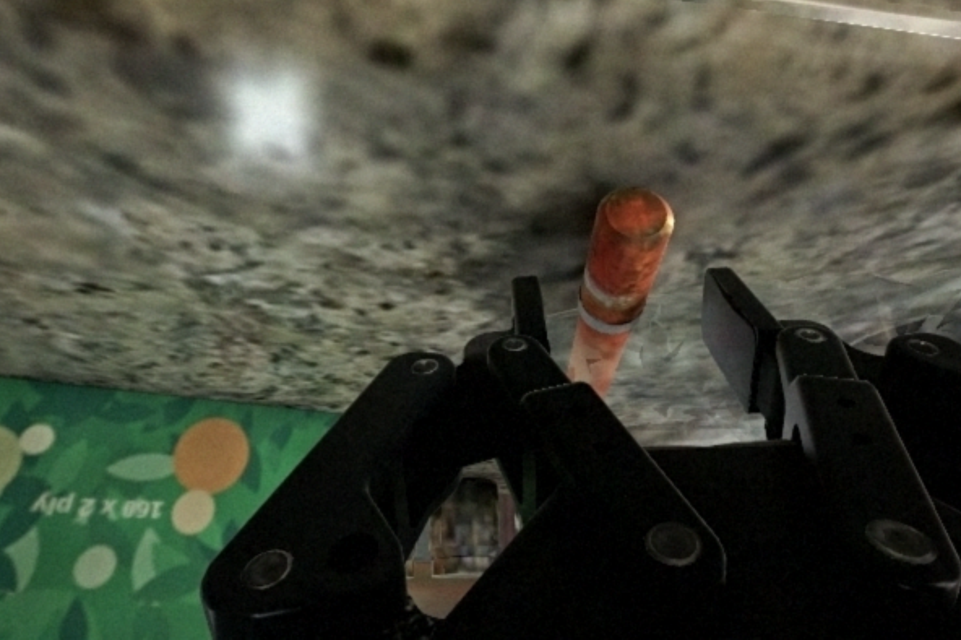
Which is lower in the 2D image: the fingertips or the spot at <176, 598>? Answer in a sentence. In the 2D image, the spot at <176, 598> appears lower than the fingertips.
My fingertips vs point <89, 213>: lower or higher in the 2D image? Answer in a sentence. The fingertips are lower in the 2D image.
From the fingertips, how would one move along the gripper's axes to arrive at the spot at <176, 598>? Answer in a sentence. Shift 157mm left, 131mm down and 18mm forward.
